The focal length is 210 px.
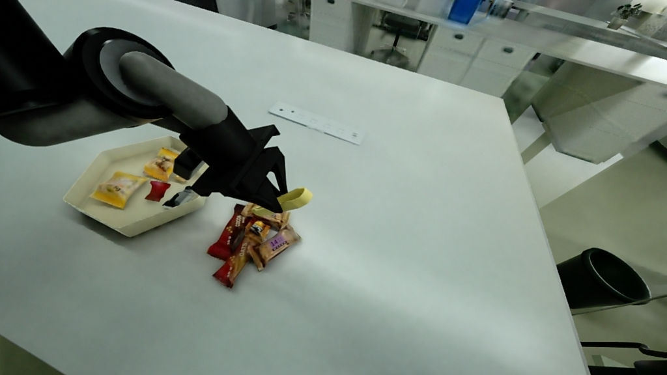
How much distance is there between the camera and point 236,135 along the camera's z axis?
8.24 inches

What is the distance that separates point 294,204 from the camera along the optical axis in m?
0.267

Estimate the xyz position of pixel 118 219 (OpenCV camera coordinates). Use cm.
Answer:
(-36.8, 5.4, 35.7)

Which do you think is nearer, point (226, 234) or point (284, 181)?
point (284, 181)

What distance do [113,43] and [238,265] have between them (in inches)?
11.44

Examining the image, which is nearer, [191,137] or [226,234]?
[191,137]

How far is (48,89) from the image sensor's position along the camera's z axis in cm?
10.9

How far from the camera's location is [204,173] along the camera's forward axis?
237mm

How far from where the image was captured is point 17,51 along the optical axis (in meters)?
0.101

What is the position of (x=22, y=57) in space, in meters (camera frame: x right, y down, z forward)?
(-0.152, -0.063, 0.102)

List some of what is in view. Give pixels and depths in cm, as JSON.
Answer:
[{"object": "small red wrapped sweet", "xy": [157, 196], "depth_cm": 38.9}, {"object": "yellow wrapped candy", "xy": [111, 195], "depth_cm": 36.4}]

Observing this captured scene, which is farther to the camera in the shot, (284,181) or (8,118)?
(284,181)

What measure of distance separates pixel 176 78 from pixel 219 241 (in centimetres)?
27.4

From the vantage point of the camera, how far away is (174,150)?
47.0 centimetres

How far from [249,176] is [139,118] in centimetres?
9.2

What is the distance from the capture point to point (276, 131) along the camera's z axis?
255 mm

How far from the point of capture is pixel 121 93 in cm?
13.5
